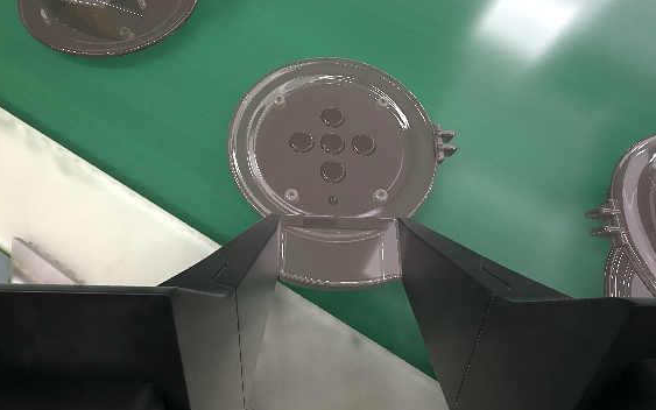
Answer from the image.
[INFO] the surface at 604,261 depth (from camera): 143 millimeters
[INFO] sensor-to-round plastic housing seen at 357,142 distance: 139 millimeters
[INFO] depth to the surface at 16,42: 150 millimeters
[INFO] front-most of the surface at 636,62, the surface at 536,295: the surface at 536,295
[INFO] more distant: the surface at 475,374 or the surface at 507,97: the surface at 507,97
[INFO] Distance (the surface at 615,69, the round plastic housing seen at 357,142): 163 millimeters
[INFO] the surface at 615,69 observed depth: 184 millimeters
